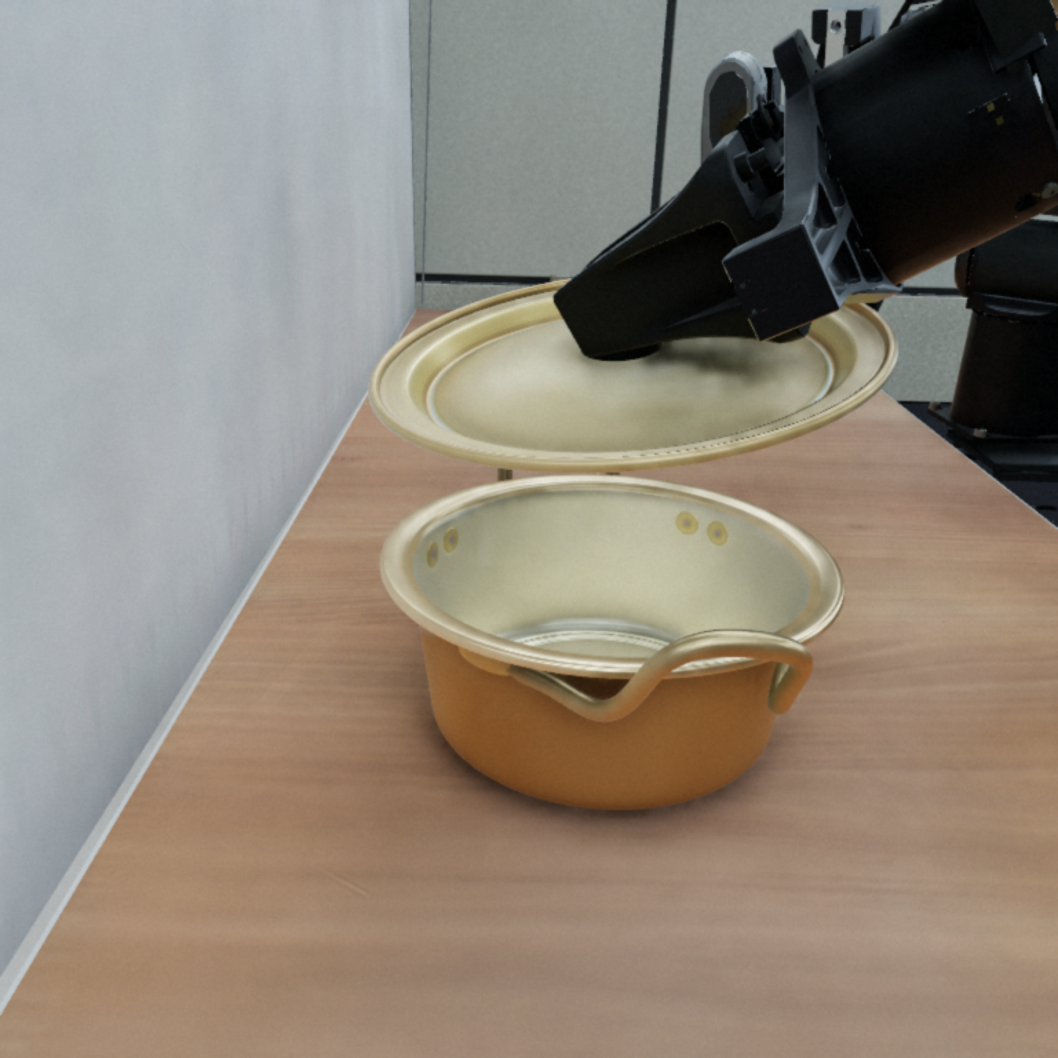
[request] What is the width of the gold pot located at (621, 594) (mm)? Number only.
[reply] 128
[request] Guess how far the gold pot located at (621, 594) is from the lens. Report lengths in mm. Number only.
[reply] 440
